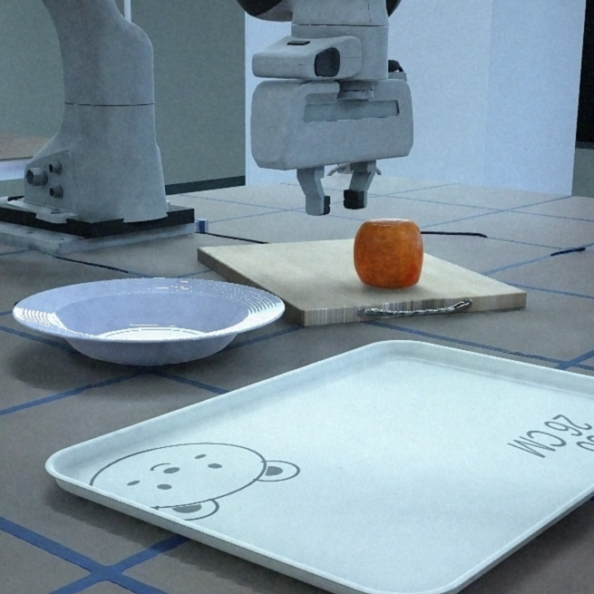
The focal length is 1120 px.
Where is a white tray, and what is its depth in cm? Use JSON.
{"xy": [473, 436], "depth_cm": 73.2}
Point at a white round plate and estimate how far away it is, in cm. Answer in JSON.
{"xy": [171, 335], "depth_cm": 95.5}
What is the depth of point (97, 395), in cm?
81.0
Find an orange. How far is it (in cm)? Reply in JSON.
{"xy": [376, 248], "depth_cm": 106.1}
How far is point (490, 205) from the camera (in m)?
1.79
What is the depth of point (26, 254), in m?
1.32
